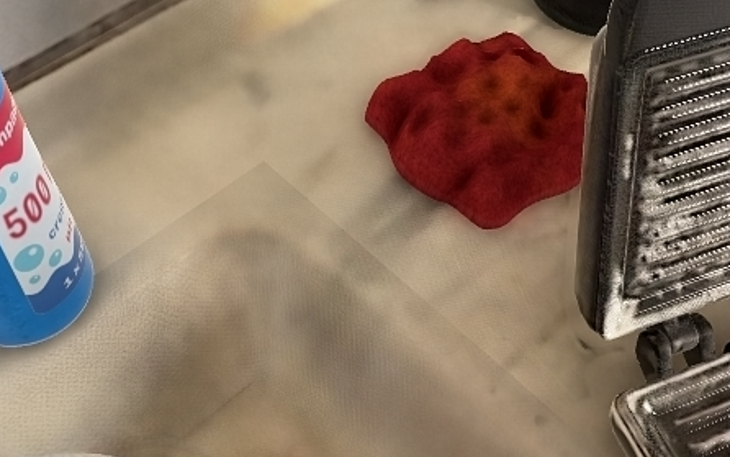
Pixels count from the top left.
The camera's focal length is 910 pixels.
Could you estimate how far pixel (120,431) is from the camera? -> 47.9 centimeters.
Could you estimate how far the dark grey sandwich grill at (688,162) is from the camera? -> 34.7 centimeters.
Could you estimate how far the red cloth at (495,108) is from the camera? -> 49.2 centimeters.
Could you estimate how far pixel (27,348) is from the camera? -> 42.8 centimeters.
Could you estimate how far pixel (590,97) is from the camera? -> 33.6 centimeters.
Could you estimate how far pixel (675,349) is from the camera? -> 38.9 centimeters.
